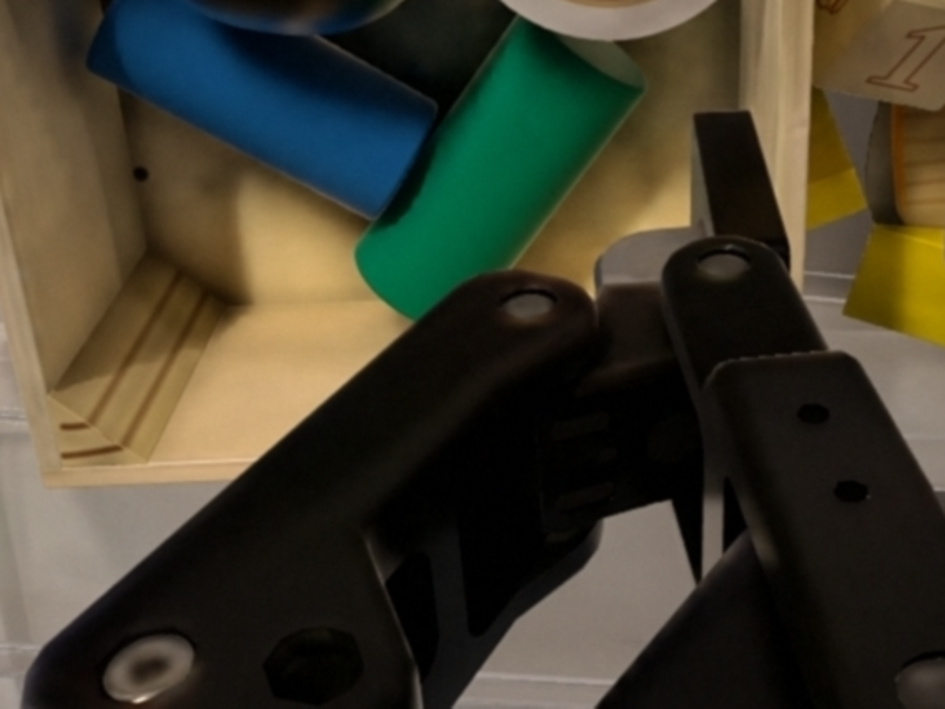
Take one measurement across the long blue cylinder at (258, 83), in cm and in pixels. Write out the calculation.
Real size ≈ 5.9 cm
Edge pixels: (109, 4), (412, 164)
Size in pixels = √((412 - 109)² + (164 - 4)²) = 343 px
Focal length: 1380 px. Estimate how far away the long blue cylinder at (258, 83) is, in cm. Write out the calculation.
Depth = focal length × real size / size in pixels = 1380 × 5.9 / 343 = 23.7 cm
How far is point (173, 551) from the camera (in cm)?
9.3
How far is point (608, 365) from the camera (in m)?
0.123
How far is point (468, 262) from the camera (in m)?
0.259
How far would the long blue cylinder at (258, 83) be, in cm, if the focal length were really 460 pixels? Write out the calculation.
Depth = focal length × real size / size in pixels = 460 × 5.9 / 343 = 7.9 cm
